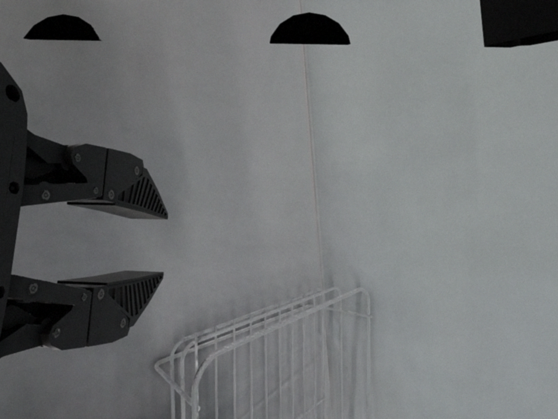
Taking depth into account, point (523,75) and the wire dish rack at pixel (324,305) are 33.2 cm apart.
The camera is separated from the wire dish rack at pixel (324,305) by 37.2 cm.
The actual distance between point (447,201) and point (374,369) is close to 30.1 cm.
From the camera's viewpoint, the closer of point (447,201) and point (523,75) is point (523,75).
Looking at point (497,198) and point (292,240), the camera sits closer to point (497,198).
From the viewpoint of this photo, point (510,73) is 34.0 cm away.
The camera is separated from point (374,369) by 50.1 cm.
